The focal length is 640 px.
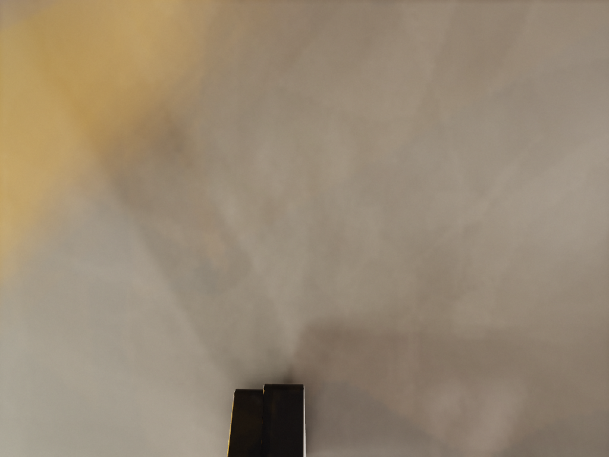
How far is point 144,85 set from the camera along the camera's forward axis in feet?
0.347

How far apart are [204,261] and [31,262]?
51mm

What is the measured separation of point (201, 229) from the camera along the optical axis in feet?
0.365

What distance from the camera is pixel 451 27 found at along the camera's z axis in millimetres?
77

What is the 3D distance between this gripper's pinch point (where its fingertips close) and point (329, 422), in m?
0.010

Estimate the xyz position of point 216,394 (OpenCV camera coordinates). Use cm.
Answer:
(-1.7, 3.3, 12.6)

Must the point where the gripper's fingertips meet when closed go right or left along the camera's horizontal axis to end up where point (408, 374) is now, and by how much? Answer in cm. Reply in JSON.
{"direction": "right", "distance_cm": 2.2}

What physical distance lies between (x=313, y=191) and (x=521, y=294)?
0.033m

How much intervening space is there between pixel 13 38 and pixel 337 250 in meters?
0.072

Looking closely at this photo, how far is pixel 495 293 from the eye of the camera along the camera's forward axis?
0.285ft

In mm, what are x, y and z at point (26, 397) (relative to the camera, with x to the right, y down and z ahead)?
(-72, 44, 167)

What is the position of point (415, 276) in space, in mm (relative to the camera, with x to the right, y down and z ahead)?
(16, 7, 92)

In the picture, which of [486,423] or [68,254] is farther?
[68,254]

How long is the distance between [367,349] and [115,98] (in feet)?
0.196

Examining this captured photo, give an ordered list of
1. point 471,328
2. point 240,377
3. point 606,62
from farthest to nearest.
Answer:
1. point 240,377
2. point 471,328
3. point 606,62

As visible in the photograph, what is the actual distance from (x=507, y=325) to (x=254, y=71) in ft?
0.166

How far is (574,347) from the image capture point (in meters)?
0.084

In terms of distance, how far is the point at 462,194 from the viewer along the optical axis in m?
0.084

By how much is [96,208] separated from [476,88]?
0.077 metres

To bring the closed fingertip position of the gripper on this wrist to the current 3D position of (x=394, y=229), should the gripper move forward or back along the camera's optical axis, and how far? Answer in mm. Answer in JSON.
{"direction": "back", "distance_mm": 21}

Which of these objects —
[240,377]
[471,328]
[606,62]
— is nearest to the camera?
[606,62]

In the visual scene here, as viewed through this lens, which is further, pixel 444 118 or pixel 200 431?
pixel 200 431

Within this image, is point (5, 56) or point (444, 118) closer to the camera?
point (444, 118)

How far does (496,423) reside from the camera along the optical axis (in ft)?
0.311

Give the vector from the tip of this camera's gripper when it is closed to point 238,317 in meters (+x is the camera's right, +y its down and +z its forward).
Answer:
(-0.006, -0.018, 0.002)

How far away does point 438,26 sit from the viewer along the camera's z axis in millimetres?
78

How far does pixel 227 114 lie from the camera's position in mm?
99
